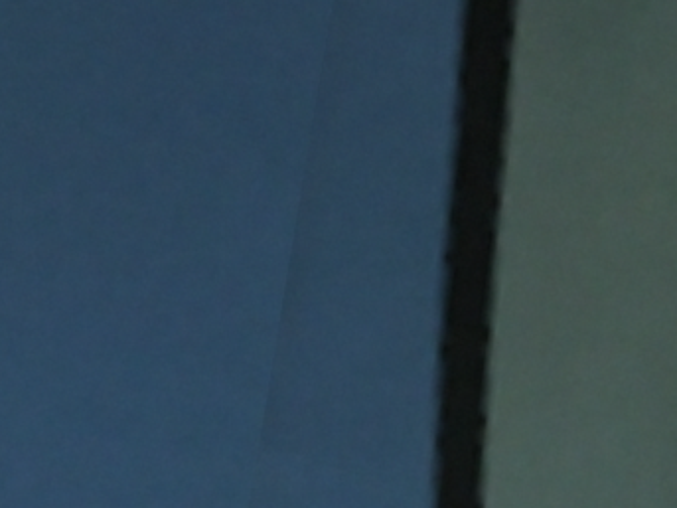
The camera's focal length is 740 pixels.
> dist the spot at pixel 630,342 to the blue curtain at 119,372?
62 mm
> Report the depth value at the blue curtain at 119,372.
73 mm
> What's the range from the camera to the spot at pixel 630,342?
97 mm
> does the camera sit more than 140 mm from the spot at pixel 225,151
No
